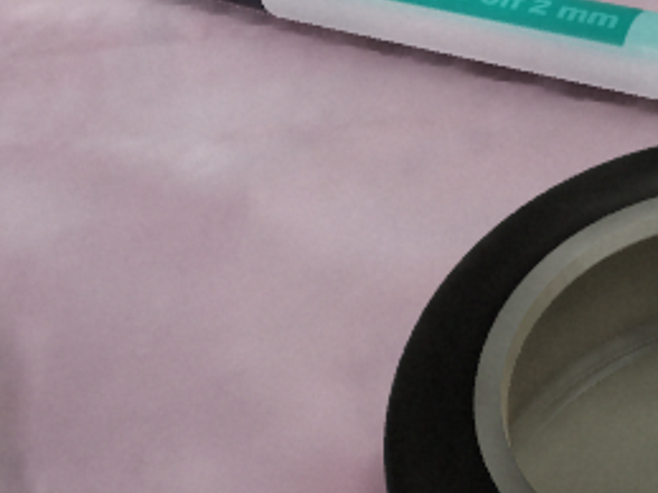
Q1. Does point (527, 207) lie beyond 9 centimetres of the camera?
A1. yes

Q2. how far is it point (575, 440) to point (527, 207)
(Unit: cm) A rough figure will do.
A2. approx. 5 centimetres

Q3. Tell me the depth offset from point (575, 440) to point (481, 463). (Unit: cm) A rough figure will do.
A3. approx. -6 centimetres

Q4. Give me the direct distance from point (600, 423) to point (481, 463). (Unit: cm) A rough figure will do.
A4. approx. 6 centimetres

